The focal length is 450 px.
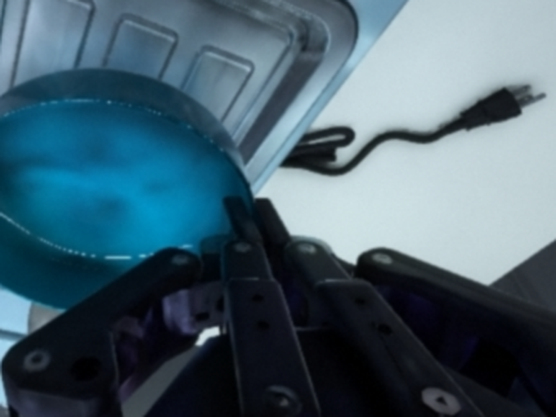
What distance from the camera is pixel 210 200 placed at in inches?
7.29

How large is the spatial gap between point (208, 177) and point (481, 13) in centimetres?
33.9

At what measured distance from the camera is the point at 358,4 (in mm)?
177

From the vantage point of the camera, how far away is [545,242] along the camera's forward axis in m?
0.68

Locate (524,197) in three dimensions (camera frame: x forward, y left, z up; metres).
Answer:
(0.607, -0.250, 0.012)

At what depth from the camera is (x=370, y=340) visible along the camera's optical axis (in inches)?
3.66

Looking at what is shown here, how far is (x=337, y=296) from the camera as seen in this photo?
0.341ft

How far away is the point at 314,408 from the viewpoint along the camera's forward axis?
0.244 feet

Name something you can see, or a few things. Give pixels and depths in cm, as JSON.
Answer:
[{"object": "black power cord", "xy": [470, 118], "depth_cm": 48.9}]

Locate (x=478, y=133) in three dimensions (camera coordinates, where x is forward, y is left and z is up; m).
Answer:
(0.521, -0.178, 0.074)

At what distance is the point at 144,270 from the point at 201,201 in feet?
0.26

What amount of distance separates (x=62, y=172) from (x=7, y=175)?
0.075ft

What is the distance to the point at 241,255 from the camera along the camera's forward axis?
121mm

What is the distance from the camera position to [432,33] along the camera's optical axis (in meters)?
0.43
